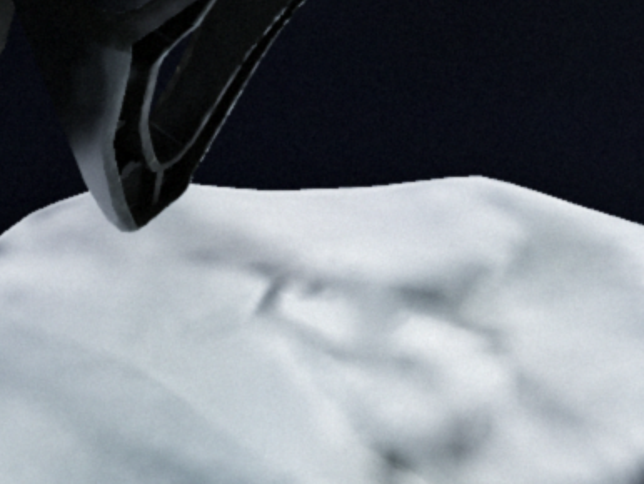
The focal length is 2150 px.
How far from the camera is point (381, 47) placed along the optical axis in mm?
387

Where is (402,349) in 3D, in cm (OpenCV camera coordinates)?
(1.3, 1.7, 33.5)

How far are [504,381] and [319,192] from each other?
1.87 inches

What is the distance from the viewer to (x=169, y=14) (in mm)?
241

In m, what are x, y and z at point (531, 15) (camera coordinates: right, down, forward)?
(0.039, -0.042, 0.398)

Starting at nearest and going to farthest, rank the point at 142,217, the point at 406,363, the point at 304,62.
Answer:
the point at 142,217 → the point at 406,363 → the point at 304,62

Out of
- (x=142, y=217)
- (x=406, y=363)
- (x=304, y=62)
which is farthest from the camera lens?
(x=304, y=62)

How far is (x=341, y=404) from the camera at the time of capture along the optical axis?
328 mm

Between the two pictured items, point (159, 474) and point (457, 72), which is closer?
point (159, 474)

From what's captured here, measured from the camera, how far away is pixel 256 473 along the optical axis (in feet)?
1.038

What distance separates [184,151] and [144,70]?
0.045 m

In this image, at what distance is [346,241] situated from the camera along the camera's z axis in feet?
1.143

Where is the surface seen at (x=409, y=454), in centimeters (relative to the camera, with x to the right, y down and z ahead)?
(1.3, 3.2, 32.4)

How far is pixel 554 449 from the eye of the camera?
1.073 ft

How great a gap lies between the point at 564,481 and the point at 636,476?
12 mm

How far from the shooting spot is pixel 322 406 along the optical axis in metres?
0.327

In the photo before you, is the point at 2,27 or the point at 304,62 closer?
the point at 2,27

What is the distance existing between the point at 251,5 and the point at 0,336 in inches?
2.77

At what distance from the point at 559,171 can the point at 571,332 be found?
41mm

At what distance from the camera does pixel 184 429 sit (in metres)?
0.320

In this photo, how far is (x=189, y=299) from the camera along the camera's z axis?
335mm

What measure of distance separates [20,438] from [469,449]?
2.64 inches
